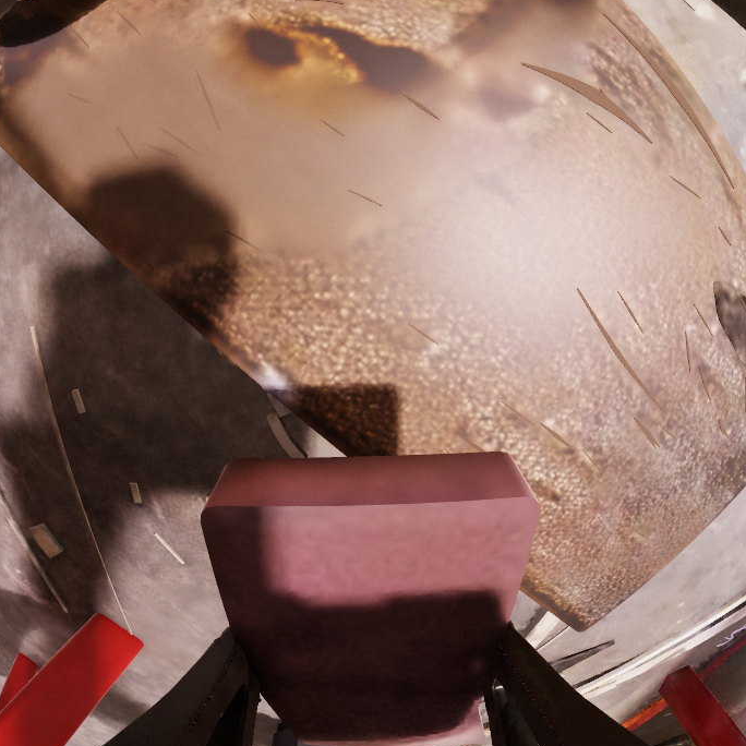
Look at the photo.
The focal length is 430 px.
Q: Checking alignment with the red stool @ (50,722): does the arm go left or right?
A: left
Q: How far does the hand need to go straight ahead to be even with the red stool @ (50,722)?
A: 2.4 cm
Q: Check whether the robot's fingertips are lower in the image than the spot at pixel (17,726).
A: no
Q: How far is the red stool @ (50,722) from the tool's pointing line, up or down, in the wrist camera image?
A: down: 18.7 cm
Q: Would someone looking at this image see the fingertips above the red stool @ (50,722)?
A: yes
